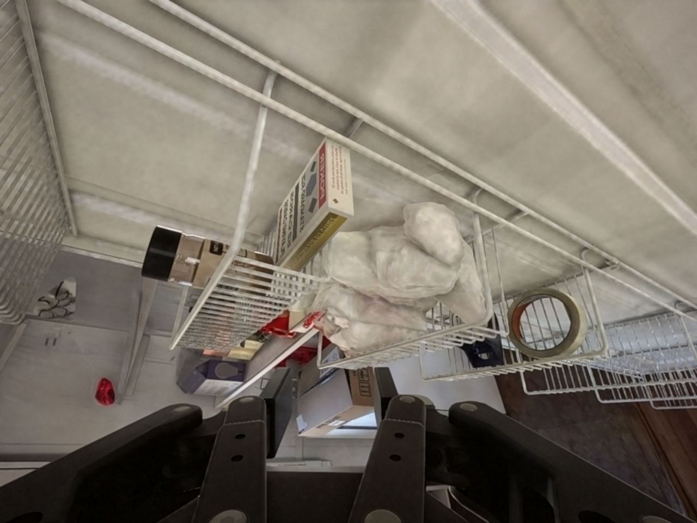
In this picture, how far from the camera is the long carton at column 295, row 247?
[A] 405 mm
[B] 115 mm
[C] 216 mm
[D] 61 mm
C
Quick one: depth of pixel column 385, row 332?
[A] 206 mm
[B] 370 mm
B
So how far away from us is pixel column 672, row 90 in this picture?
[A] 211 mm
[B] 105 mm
A
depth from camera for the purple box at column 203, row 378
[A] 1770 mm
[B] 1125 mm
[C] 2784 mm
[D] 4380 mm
B
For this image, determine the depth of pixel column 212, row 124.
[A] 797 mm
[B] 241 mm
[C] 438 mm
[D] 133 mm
B
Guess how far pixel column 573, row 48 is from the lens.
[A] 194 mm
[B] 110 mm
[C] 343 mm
A
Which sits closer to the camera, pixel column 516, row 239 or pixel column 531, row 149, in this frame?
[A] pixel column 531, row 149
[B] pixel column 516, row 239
A
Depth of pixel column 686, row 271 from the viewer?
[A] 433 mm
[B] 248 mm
A
